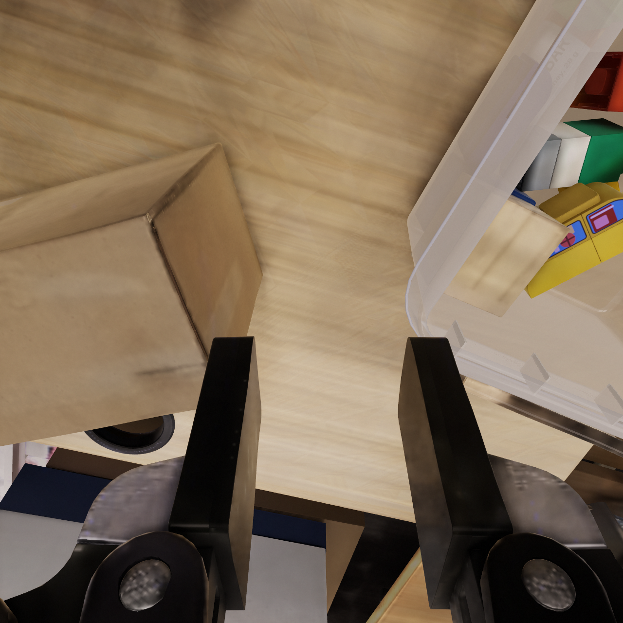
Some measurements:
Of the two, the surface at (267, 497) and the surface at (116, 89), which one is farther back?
The surface at (267, 497)
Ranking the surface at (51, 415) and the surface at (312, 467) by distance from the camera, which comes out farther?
The surface at (312, 467)
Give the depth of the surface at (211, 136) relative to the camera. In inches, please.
13.4 inches
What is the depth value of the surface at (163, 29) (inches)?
12.2 inches
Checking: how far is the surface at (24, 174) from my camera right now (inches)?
14.0 inches
